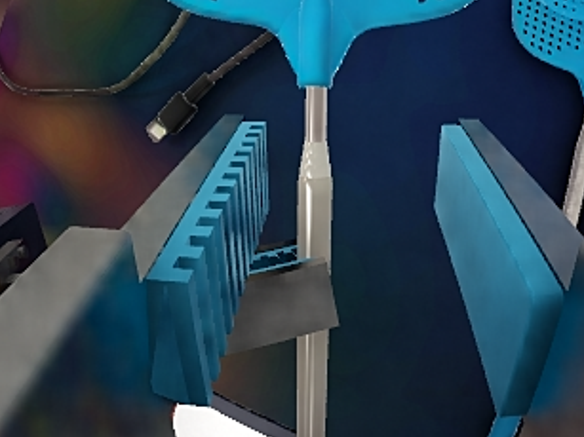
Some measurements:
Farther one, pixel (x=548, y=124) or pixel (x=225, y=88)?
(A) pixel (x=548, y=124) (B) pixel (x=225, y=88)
B
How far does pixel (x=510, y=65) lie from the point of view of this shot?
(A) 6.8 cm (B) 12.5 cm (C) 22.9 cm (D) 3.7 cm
C
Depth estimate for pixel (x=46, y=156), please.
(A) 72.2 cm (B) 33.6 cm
B
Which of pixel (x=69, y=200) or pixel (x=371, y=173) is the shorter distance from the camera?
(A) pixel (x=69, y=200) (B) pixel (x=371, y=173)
B
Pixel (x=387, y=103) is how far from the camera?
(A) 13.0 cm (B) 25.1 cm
B
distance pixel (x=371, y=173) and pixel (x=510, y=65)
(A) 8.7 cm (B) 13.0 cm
A
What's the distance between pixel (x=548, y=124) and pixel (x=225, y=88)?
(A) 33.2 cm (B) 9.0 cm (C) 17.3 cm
C
